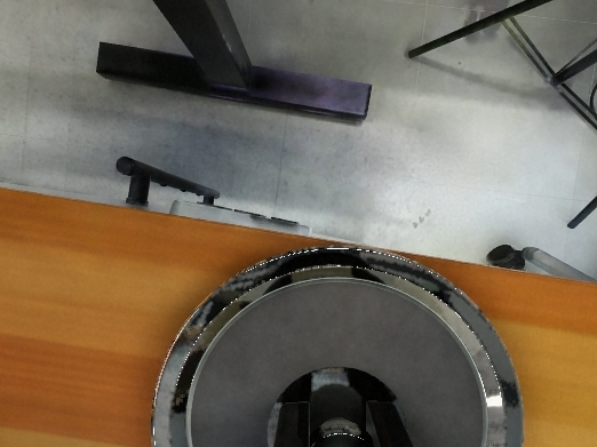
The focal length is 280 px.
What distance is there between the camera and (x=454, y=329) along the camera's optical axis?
6.9 centimetres

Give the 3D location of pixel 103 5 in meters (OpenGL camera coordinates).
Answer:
(-0.445, 0.499, -0.705)

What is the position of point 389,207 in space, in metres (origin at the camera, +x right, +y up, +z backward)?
(0.219, 0.035, -0.648)

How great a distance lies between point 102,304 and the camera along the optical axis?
0.09 metres

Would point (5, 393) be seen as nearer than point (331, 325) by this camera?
No

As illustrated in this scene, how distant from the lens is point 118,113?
2.288ft

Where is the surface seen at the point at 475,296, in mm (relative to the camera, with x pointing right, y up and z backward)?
(56, -23, -82)

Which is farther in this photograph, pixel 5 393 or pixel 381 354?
pixel 5 393

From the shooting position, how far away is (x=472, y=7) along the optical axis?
645 mm

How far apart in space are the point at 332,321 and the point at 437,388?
0.108 feet

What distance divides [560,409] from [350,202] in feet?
1.93

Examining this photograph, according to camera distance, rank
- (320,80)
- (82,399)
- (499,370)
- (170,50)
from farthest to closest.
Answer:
(170,50) > (320,80) > (82,399) > (499,370)

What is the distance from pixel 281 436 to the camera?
0.181ft

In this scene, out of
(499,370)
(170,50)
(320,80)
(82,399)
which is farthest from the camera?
(170,50)

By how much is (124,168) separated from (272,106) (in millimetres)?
494

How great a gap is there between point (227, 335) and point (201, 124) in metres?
0.69

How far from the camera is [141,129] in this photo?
2.274ft

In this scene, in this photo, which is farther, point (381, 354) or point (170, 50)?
point (170, 50)

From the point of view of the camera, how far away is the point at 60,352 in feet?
0.30

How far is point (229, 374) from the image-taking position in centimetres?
7.2

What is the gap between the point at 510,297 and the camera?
0.08 m

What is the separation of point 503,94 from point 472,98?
2.81 inches

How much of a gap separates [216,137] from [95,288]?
2.105ft
